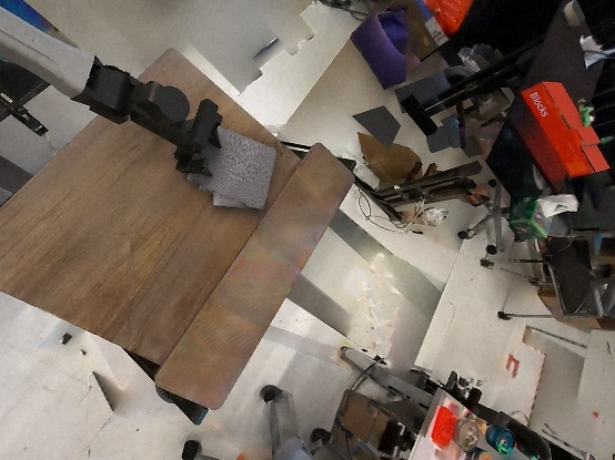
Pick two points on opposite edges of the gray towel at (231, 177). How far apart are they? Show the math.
True size ≈ 19.4 cm
Edge pixels: (220, 206), (247, 137)
Size in pixels = sqrt((247 - 220)^2 + (206 - 137)^2) = 74 px
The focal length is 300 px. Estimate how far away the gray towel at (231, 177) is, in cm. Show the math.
Distance from the camera = focal length * true size / size in pixels = 300 * 19.4 / 74 = 78.6 cm
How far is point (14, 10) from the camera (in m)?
0.585
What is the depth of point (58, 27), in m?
1.193
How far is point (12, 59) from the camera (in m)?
0.423
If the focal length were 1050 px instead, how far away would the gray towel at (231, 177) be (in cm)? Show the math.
Distance from the camera = focal length * true size / size in pixels = 1050 * 19.4 / 74 = 275.3 cm
